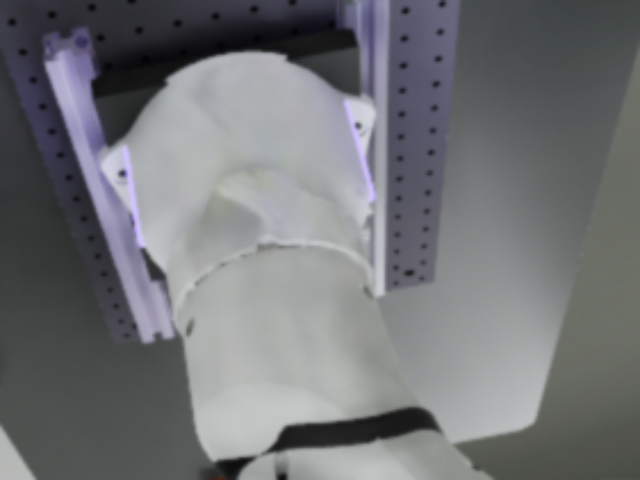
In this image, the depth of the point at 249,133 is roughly 54.2 cm.
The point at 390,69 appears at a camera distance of 66.6 cm.
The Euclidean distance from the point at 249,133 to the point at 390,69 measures 16.5 cm.
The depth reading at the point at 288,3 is 59.6 cm.
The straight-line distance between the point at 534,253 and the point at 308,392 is 52.3 cm.
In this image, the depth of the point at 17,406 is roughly 94.8 cm.
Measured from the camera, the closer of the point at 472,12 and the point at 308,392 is the point at 308,392.
